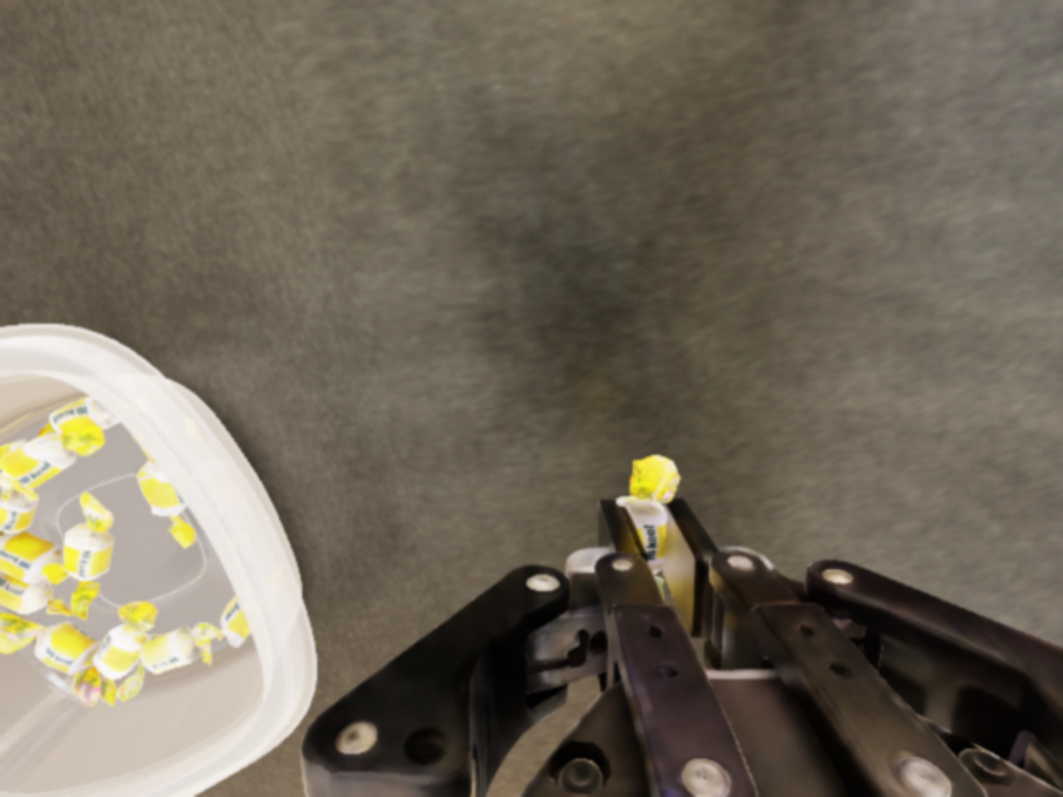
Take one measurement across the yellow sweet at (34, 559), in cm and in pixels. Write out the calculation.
Actual size ≈ 2.0 cm
Endpoints: (34, 534), (34, 582)
Size in the image = 582 − 534 = 48 px
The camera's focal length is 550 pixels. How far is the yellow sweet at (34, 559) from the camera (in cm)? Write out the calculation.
Distance from the camera = focal length × actual size ÷ size in the image = 550 × 2.0 ÷ 48 = 22.9 cm
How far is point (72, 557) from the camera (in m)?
0.225
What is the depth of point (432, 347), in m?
0.220
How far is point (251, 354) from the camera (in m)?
0.221
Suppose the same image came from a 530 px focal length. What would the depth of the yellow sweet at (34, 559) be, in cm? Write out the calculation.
Distance from the camera = focal length × actual size ÷ size in the image = 530 × 2.0 ÷ 48 = 22.1 cm
